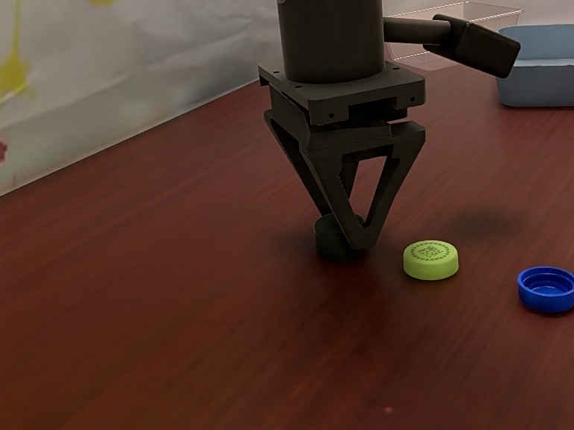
Please verify whether the lens is less than 50 cm from the blue bottle cap at (551, 296). True or false?
true
How far back from the lens is point (488, 41)? (Unit: cm) No need to be exact.
approximately 41 cm
Compute the depth of the yellow green bottle cap at (423, 267) in camera coordinates. (Unit: cm) No need to be exact.
approximately 40 cm
distance camera point (120, 213)
(Unit: cm) No need to be exact.
approximately 53 cm
I need the depth offset of point (559, 59) relative to point (327, 207), please. (Unit: cm) No need to be exact.
approximately 33 cm
Is point (451, 329) out past 17 cm from the camera? True or false?
true
Please tell me the depth of point (208, 361) as seen from the camera. (Unit: cm) No need to be exact.
approximately 36 cm
Find the distance between point (327, 207) and the yellow green bottle cap at (423, 267). (Unit: cm) No need to be exact.
approximately 9 cm
